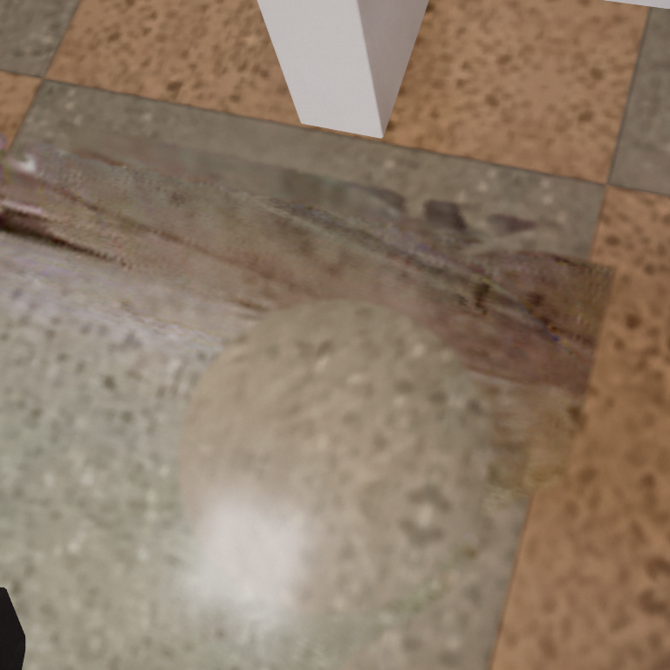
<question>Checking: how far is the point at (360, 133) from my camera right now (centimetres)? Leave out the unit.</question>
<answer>97.6</answer>
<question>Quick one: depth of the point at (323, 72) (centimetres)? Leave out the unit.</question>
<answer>87.7</answer>
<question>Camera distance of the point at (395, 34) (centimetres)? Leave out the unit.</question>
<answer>91.0</answer>
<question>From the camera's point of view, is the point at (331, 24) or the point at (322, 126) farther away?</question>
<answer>point at (322, 126)</answer>
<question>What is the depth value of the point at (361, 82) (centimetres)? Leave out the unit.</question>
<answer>87.2</answer>
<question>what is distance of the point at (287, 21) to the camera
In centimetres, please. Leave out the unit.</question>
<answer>81.0</answer>
